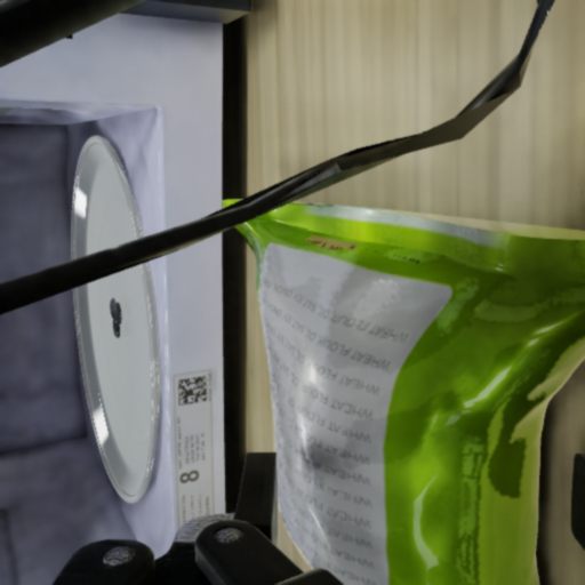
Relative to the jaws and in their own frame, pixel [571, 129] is 37 millimeters to the right, 89 millimeters up and 6 millimeters forward.
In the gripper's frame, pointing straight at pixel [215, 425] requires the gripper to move down.
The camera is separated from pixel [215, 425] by 340 millimeters.
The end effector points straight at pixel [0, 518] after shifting 255 millimeters to the left and 164 millimeters down.
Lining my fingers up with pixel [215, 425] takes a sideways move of 77 millimeters to the left.
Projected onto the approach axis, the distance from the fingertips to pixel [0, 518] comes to 279 millimeters.
